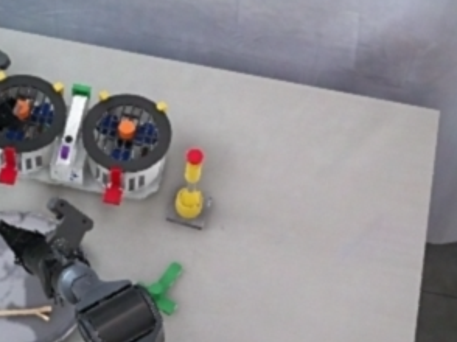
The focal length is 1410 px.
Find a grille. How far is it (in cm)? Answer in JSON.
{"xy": [123, 134], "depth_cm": 230.9}
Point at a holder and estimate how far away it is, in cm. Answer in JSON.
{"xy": [179, 212], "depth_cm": 236.2}
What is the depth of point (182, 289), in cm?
231.2
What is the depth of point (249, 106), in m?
2.50
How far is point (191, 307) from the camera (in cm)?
229.9
